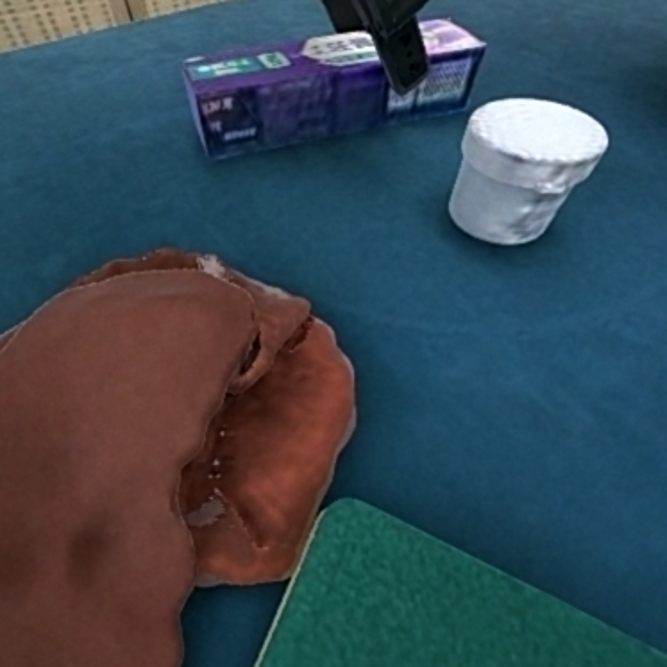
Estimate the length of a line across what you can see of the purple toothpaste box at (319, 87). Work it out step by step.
Real span: about 18.6 cm
Endpoints: (191, 110), (482, 58)
Span in the image = sqrt((482 - 191)^2 + (110 - 58)^2) = 296 px
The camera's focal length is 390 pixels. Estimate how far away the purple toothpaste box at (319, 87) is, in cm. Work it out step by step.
Depth = focal length * real span / span in the image = 390 * 18.6 / 296 = 24.5 cm
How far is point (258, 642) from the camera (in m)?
0.103
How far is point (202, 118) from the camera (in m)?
0.223
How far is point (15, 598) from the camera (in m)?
0.091
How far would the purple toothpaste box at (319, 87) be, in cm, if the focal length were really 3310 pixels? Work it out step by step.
Depth = focal length * real span / span in the image = 3310 * 18.6 / 296 = 208.0 cm
